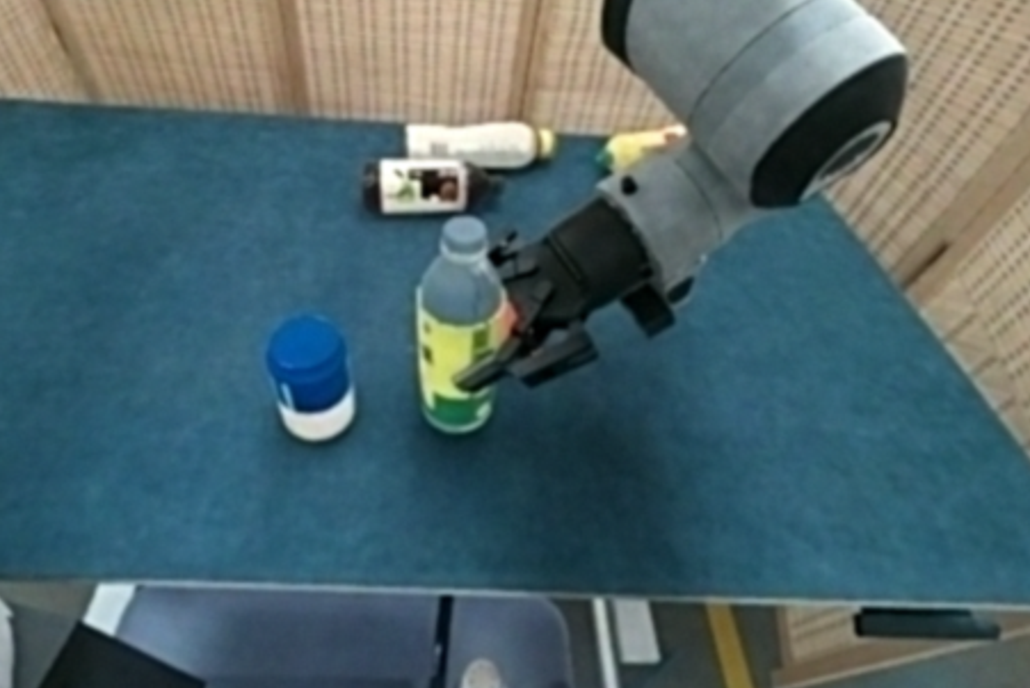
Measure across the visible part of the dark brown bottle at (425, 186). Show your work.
Actual size: about 17.4 cm
Edge pixels: (360, 186), (491, 186)
Size in pixels = 491 - 360 = 131 px
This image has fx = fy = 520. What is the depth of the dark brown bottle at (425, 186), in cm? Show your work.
Distance from the camera = focal length * actual size / size in pixels = 520 * 17.4 / 131 = 69.1 cm
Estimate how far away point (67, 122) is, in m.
0.822
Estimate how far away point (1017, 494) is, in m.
0.486
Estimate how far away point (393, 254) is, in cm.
65.8
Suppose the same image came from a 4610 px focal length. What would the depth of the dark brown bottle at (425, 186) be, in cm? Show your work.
Distance from the camera = focal length * actual size / size in pixels = 4610 * 17.4 / 131 = 612.3 cm
